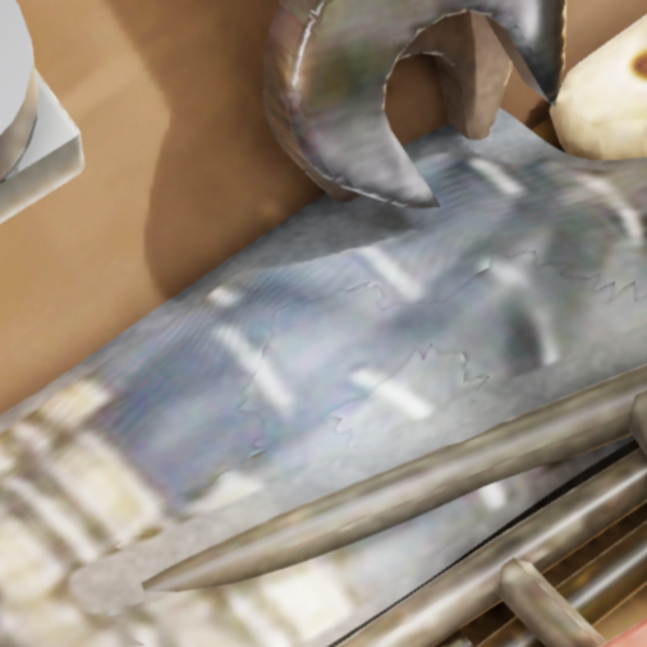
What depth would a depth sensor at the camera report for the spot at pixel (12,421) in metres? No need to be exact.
0.61 m

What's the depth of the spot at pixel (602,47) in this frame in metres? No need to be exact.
0.63 m

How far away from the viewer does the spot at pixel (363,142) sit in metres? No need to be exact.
0.58 m

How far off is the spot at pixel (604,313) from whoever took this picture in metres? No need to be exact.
0.58 m

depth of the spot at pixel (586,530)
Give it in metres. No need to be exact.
0.56 m

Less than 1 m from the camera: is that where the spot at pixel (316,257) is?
Yes

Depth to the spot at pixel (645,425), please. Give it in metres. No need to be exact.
0.56 m

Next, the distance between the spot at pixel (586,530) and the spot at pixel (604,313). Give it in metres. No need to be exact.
0.04 m

